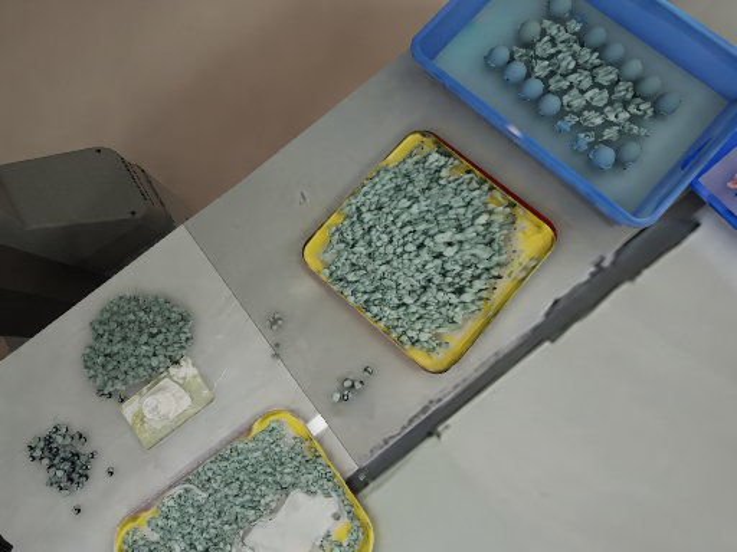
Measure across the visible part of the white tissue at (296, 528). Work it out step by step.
Physical span ≈ 5.7 cm
Endpoints: (280, 510), (312, 545)
Span in pixels = √((312 - 280)² + (545 - 510)²) = 47 px
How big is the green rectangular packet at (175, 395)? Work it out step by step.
Physical span ≈ 10.7 cm
Endpoints: (133, 428), (201, 376)
Span in pixels = √((201 - 133)² + (428 - 376)²) = 86 px
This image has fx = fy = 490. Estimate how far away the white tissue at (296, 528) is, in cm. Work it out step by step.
Depth = focal length · physical span / span in pixels = 490 · 5.7 / 47 = 59.4 cm
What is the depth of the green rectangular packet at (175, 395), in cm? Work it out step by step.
Depth = focal length · physical span / span in pixels = 490 · 10.7 / 86 = 61.0 cm
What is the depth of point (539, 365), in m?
0.605
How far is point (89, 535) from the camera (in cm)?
60.5
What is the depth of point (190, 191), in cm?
149.2
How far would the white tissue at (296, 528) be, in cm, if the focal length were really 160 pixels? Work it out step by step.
Depth = focal length · physical span / span in pixels = 160 · 5.7 / 47 = 19.4 cm
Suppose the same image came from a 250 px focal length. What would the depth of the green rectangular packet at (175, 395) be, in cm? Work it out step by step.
Depth = focal length · physical span / span in pixels = 250 · 10.7 / 86 = 31.1 cm
